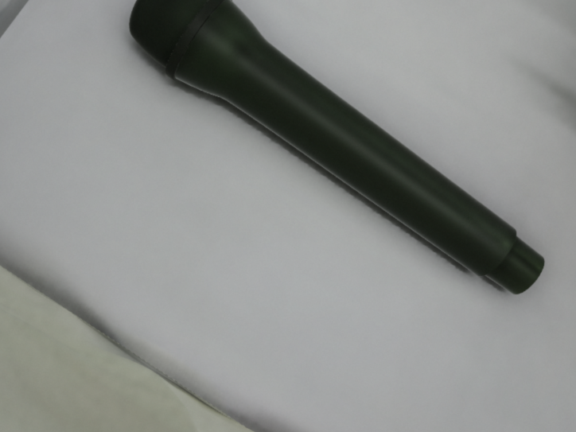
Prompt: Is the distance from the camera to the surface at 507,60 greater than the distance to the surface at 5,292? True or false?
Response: true

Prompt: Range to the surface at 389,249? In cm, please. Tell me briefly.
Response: Estimated at 36.0 cm.

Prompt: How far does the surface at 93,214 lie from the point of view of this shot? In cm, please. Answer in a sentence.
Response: I'd estimate 34.5 cm.

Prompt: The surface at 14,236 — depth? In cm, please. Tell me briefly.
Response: Roughly 33.9 cm from the viewpoint.

